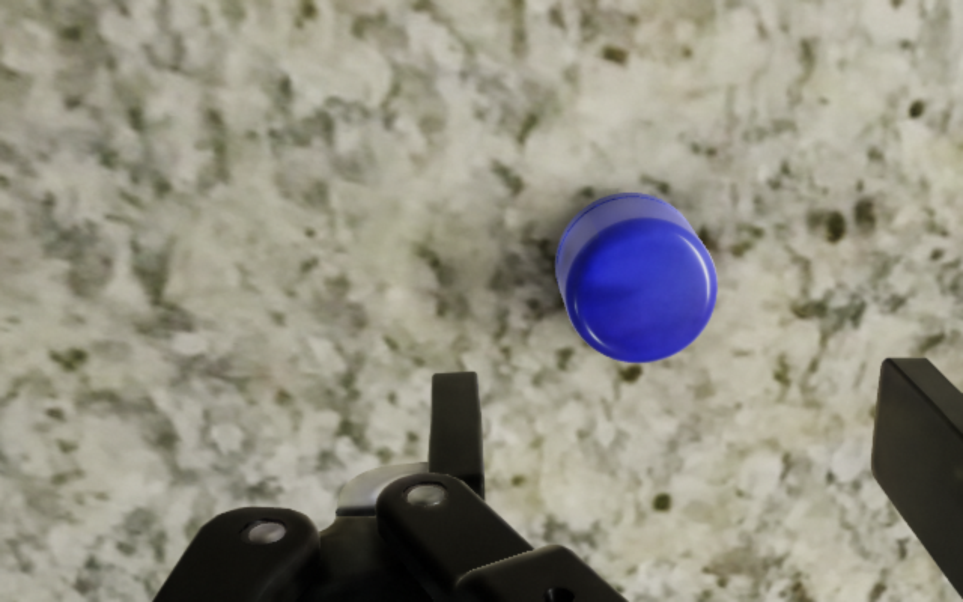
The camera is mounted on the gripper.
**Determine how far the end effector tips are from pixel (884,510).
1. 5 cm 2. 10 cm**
2

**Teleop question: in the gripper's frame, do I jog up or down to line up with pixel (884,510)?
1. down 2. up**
1

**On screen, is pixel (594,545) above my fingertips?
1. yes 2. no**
2

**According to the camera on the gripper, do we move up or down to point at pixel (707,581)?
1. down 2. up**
1

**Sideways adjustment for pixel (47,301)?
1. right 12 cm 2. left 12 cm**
2

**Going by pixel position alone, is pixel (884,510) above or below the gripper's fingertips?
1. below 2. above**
1

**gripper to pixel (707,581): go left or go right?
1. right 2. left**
1

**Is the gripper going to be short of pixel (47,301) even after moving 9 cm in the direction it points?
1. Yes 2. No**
2

